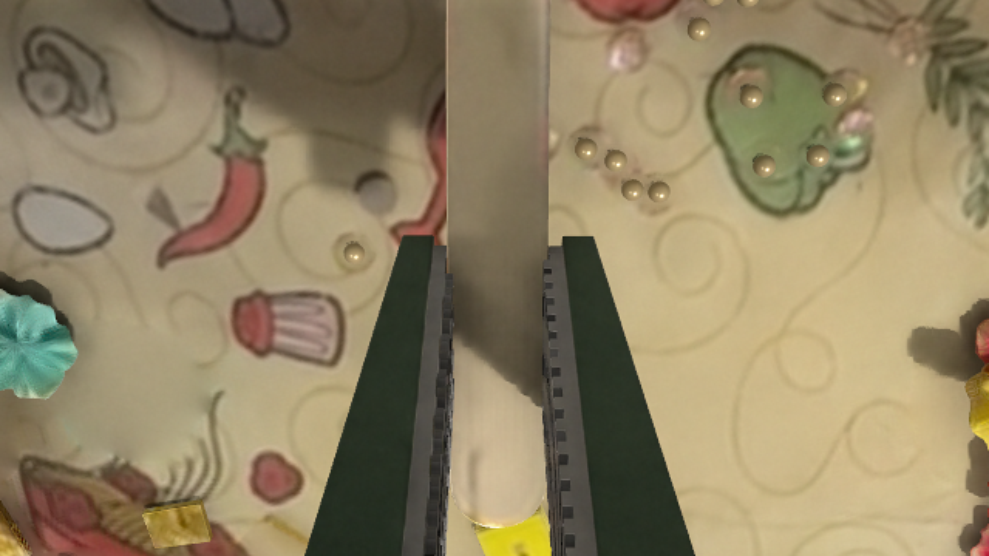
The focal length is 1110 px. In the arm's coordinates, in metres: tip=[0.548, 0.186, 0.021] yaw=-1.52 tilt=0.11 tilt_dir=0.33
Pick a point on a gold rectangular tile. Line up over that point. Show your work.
Gold rectangular tile: pixel (183, 515)
Going straight down, the gripper lands at: (505, 195)
Offset right in the image ≈ -0.072 m
Offset up in the image ≈ -0.074 m
Image right, in the arm's axes = (cos(yaw), sin(yaw)) = (cos(-1.52), sin(-1.52)) = (0.051, -0.999)
Image up, in the arm's axes = (-sin(yaw), cos(yaw)) = (0.999, 0.051)
Move = offset right × image right + offset up × image up = -0.072 × (0.051, -0.999) + (-0.074) × (0.999, 0.051) = (-0.078, 0.068) m
Goal = tip + move = (0.548, 0.186) + (-0.078, 0.068) = (0.470, 0.254) m
Distance to move = √((-0.078)² + 0.068²) = 0.103 m
Lined up before moving (within 0.02 m)? 0.103 ≥ 0.02, so no
